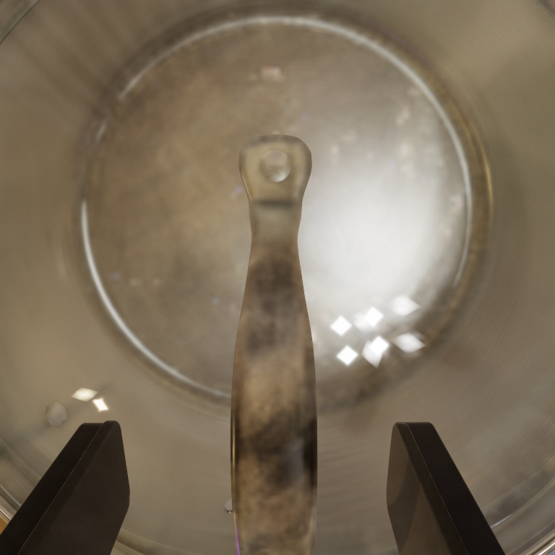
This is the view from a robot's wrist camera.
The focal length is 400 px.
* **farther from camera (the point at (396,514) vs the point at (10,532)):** the point at (396,514)
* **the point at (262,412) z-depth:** 0.061 m
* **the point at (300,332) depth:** 0.064 m
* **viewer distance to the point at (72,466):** 0.065 m
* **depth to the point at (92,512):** 0.065 m
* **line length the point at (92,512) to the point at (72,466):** 0.008 m
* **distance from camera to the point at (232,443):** 0.063 m
